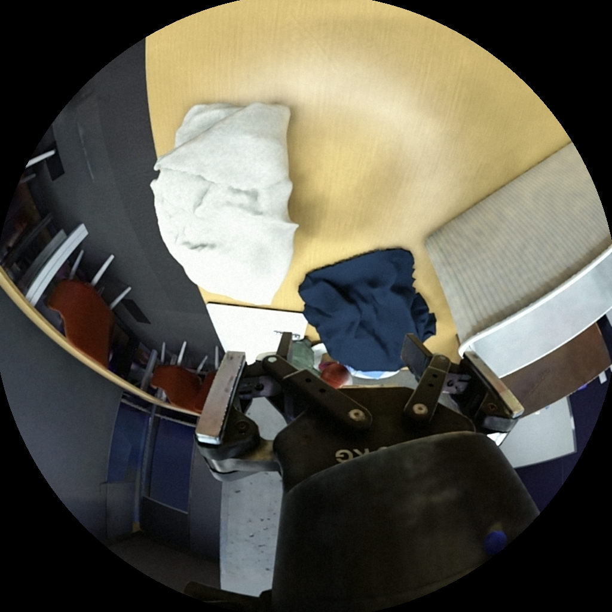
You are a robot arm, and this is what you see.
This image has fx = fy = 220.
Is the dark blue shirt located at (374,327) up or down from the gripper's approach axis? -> Down
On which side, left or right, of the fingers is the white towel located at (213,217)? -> Left
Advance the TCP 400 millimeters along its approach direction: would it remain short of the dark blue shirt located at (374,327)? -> No
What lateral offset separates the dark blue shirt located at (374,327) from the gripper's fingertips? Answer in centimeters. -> Right 7.8 centimeters
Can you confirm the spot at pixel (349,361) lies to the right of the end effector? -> Yes
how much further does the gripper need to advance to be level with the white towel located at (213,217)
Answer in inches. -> 1.3 inches
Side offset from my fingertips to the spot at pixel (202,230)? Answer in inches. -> Left 5.8 inches
